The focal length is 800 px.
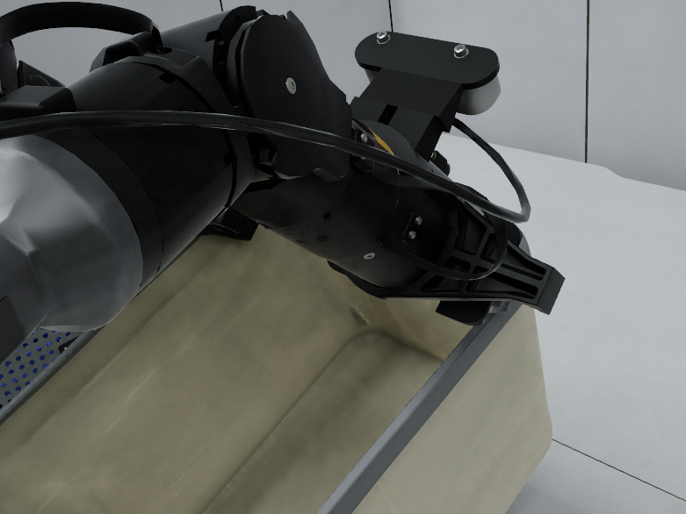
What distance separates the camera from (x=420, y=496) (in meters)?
0.47

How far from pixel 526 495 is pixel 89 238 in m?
0.60

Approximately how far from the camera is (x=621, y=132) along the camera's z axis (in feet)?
4.21

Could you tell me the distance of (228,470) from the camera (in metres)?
0.69

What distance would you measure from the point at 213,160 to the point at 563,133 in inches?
47.88

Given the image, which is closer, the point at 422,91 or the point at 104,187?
the point at 104,187

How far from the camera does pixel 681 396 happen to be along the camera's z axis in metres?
0.79

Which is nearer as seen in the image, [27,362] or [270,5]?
[27,362]

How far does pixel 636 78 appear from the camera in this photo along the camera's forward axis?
4.016 ft

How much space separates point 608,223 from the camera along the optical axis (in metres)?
1.12

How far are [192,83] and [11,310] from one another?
0.09 m

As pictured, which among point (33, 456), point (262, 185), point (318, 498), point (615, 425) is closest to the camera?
point (262, 185)

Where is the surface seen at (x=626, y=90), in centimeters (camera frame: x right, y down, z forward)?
(44.5, -26.1, 124.5)

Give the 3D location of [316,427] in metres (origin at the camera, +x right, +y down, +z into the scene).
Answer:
(-0.023, 0.149, 0.702)

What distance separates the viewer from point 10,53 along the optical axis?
1.531ft

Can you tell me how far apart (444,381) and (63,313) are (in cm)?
27.5

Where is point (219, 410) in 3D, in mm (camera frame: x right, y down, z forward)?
(-101, 126, 661)

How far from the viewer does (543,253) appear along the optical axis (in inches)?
42.16

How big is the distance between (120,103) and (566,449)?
2.092ft

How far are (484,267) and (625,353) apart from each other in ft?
1.84

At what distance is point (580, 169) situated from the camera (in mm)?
1290

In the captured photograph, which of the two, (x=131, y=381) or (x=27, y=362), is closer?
(x=131, y=381)

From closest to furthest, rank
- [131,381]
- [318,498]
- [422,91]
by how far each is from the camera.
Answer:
1. [422,91]
2. [131,381]
3. [318,498]
